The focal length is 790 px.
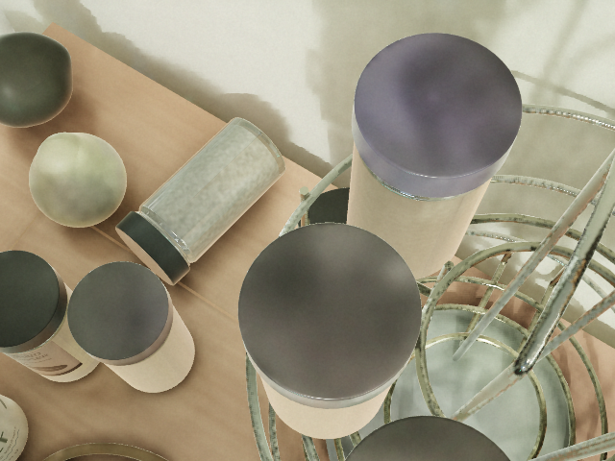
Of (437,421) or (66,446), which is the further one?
(66,446)

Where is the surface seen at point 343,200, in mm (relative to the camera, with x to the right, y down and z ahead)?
(16, -13, 348)

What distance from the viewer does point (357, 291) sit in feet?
0.625

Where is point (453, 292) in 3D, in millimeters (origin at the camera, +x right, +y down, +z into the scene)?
(79, 34, 435)

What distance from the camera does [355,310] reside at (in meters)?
0.189

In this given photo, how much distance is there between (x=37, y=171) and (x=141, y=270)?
0.329 feet

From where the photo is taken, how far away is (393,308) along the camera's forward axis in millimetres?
189

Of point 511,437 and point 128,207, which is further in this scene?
point 128,207

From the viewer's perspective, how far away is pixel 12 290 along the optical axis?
1.123 ft

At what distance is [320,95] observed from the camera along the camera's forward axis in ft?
1.334

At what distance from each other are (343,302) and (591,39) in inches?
5.31

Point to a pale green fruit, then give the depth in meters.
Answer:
[81,164], 0.400 meters

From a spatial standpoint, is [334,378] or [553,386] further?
[553,386]

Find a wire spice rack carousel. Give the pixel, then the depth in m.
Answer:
(491, 394), 0.190 m

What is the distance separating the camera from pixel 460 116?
0.680 ft

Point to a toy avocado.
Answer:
[30,82]

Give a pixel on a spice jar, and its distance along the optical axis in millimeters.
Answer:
(4, 299), 341 millimeters

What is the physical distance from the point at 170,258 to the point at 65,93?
12.2 cm

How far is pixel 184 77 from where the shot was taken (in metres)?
0.495

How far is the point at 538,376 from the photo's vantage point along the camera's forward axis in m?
0.408

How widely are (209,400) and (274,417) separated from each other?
0.063 meters
